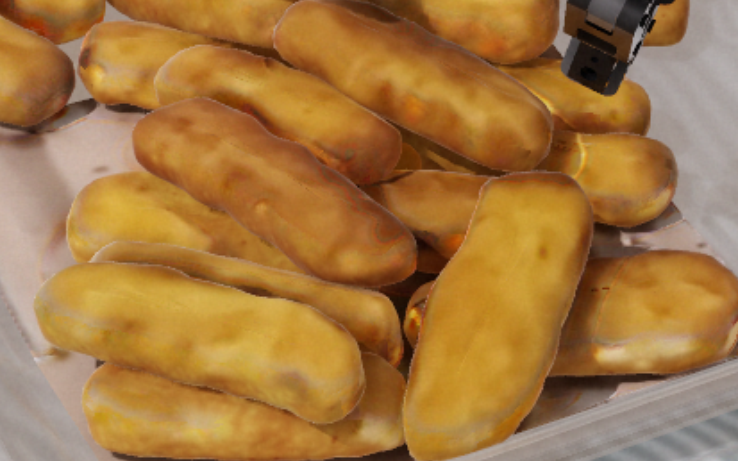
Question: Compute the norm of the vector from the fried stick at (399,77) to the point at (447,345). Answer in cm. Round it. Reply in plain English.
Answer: About 12 cm, straight-line.

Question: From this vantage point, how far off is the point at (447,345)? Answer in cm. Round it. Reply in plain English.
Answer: Looks like 96 cm.

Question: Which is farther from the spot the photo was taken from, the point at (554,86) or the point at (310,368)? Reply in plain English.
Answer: The point at (554,86) is deeper.

